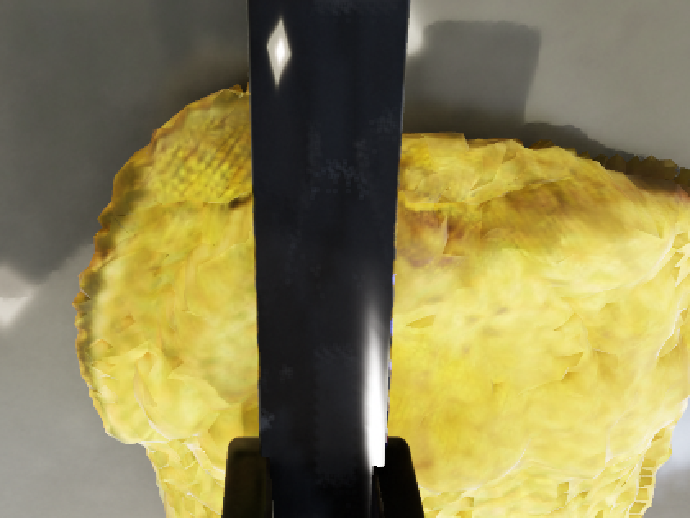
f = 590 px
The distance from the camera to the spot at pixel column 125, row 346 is 121 mm.
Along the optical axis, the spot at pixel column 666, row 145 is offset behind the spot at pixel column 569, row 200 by 21 mm.
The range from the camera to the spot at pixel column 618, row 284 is 138 mm.
